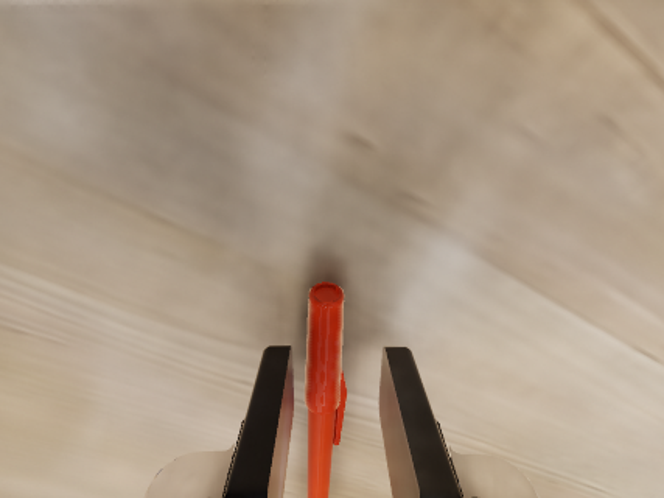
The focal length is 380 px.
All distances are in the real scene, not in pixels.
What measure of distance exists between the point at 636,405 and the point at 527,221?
3.24 inches

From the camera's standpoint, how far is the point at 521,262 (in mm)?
84

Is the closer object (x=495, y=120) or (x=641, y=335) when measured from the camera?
(x=495, y=120)

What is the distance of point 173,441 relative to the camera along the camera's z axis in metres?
0.13

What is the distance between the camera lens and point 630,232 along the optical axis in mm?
80

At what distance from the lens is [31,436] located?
0.13 m

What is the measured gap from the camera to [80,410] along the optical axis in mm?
117

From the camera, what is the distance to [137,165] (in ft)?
0.23

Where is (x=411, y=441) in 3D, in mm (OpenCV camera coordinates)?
(13, 32, 63)

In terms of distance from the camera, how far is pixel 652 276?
87mm

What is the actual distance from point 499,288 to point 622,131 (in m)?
0.04

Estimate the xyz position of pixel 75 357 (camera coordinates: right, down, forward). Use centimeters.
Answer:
(-7.0, 2.9, 10.2)

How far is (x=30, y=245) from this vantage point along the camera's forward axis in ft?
0.27

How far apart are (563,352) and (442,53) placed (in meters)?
0.08

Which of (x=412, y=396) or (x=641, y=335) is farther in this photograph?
(x=641, y=335)

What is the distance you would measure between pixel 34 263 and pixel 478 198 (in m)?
0.10

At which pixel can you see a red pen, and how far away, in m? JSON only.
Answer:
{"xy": [325, 431], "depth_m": 0.108}
